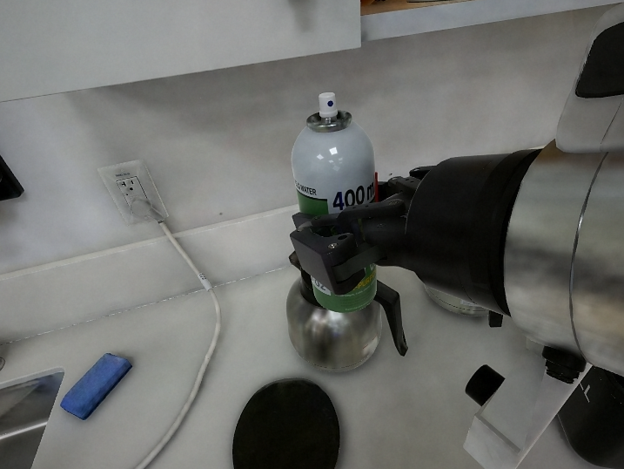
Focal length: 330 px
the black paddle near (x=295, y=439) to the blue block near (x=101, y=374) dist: 14.0 in
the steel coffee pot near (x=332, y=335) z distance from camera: 19.5 in
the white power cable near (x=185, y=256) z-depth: 25.3 in
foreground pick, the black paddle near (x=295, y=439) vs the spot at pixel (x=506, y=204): the spot at pixel (x=506, y=204)
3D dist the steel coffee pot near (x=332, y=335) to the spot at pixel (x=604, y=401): 12.5 in
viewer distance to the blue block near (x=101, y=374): 22.6 in
